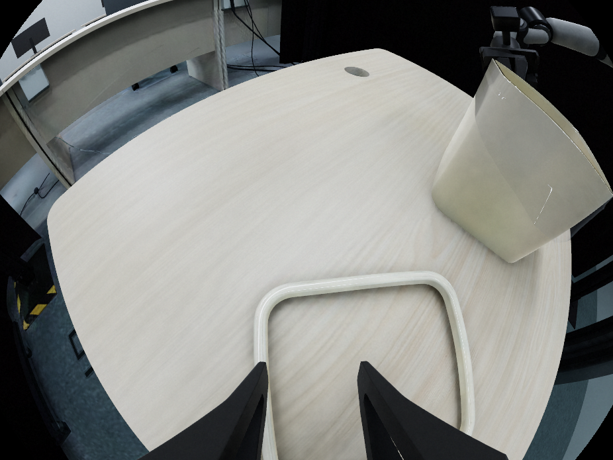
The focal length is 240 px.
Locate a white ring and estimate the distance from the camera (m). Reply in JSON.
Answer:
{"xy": [368, 282], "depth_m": 0.166}

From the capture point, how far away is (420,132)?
302 mm

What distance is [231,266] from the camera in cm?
18.0

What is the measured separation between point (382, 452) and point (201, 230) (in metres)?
0.197

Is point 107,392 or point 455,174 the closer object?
point 107,392

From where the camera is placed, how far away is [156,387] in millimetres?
125

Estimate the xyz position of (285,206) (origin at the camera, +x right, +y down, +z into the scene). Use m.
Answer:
(-0.018, -0.020, 0.213)

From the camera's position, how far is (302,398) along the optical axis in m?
0.137

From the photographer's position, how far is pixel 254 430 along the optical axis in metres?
0.071

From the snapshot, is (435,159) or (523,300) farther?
(435,159)

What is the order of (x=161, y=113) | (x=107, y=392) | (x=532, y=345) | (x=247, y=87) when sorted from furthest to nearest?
(x=161, y=113) > (x=247, y=87) > (x=532, y=345) > (x=107, y=392)

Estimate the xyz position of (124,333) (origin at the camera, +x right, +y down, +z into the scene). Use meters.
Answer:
(-0.143, 0.081, 0.140)

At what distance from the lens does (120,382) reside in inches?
4.72

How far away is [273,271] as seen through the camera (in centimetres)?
18.2

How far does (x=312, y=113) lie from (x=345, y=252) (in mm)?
198

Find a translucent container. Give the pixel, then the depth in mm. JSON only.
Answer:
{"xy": [522, 122], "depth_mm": 112}

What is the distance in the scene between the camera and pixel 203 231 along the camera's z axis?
19.2 centimetres

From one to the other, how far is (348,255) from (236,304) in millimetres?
96

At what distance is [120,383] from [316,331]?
6.36 inches
